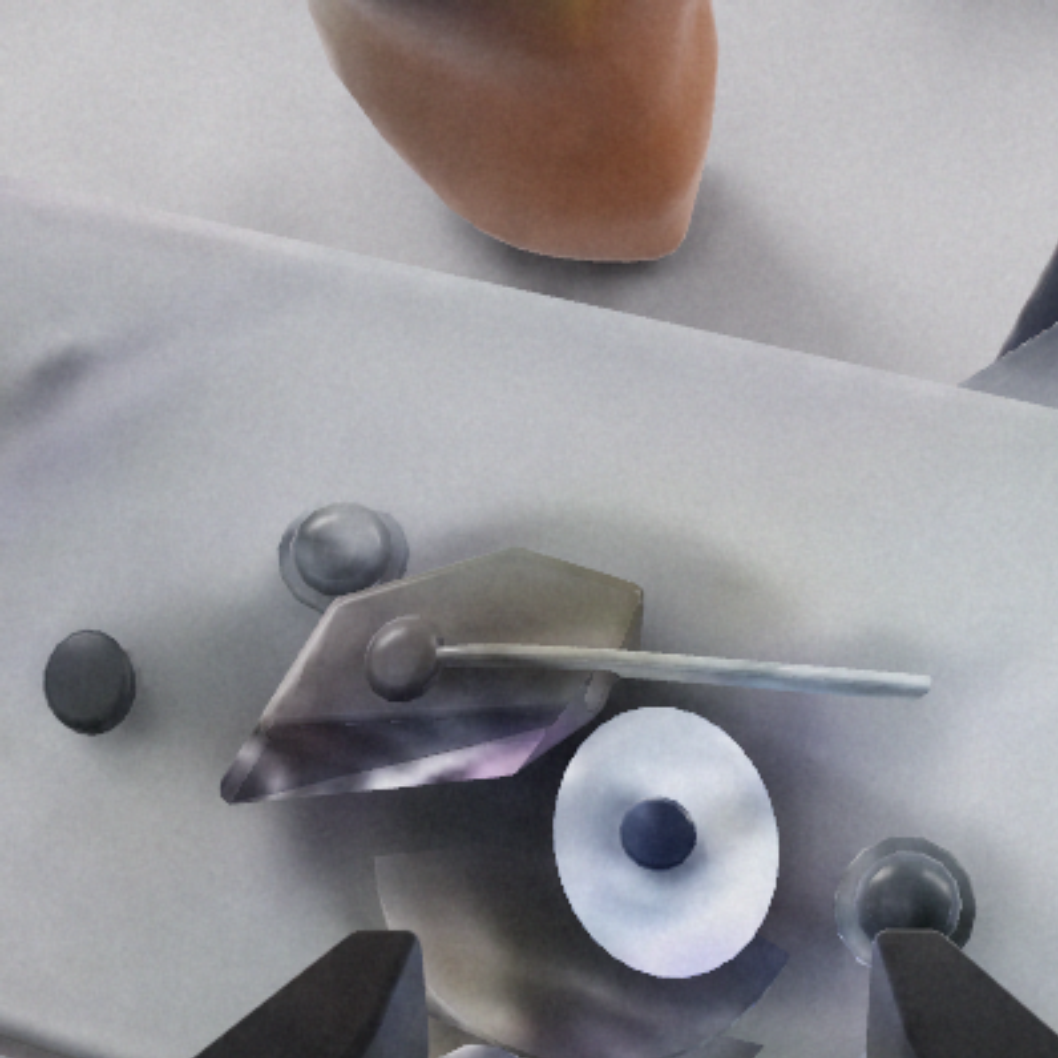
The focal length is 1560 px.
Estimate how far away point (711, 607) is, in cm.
13.8
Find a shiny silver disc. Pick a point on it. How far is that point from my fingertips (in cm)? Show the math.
Where the fingertips would meet: at (647, 1001), depth ≈ 10.1 cm
Shiny silver disc: at (647, 937), depth ≈ 11.9 cm
Forward = object depth - fingertip depth = 11.9 - 10.1 = 1.8 cm
Right of the fingertips ≈ 0.0 cm
Down from the fingertips ≈ -0.1 cm
Total distance = √(forward² + right² + down²) = √(1.8² + 0.0² + (-0.1)²) = 1.8 cm
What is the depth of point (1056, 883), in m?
0.13
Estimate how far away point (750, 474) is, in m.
0.14
